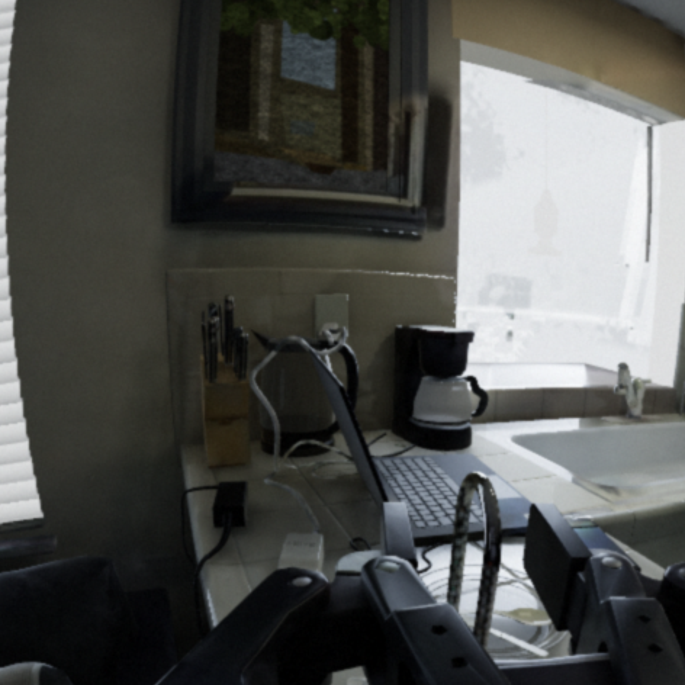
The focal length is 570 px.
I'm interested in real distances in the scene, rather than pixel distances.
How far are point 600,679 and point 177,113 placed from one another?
1222 millimetres

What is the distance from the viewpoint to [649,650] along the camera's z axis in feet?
0.24

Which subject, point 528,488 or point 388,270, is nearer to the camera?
point 528,488

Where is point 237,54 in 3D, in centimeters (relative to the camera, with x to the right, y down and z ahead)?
(-22.3, -63.9, 113.0)

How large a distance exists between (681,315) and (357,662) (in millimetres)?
1836

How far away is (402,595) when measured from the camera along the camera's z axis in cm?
10.0

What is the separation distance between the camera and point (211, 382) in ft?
3.25

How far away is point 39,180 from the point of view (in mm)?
1046

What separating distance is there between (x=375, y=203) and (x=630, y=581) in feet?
3.88

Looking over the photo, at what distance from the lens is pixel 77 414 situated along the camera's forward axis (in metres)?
1.11

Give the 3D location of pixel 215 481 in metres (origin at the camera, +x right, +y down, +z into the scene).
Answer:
(-0.226, 0.239, 0.964)

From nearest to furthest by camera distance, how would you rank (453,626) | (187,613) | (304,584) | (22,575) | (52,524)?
1. (453,626)
2. (304,584)
3. (22,575)
4. (52,524)
5. (187,613)

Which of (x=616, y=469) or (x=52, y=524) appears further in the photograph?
(x=616, y=469)

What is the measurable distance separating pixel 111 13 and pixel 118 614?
1.23 m

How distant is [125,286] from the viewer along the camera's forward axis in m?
1.13

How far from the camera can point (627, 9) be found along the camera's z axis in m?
1.41

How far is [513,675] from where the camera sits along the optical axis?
78 millimetres

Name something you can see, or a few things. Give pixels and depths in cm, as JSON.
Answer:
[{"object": "black appliance", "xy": [414, 346], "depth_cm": 123.0}, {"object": "metal paper towel holder", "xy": [481, 488], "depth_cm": 15.1}, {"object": "coffee pot", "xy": [453, 409], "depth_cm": 112.7}, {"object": "wooden knife block", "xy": [227, 404], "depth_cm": 102.9}]
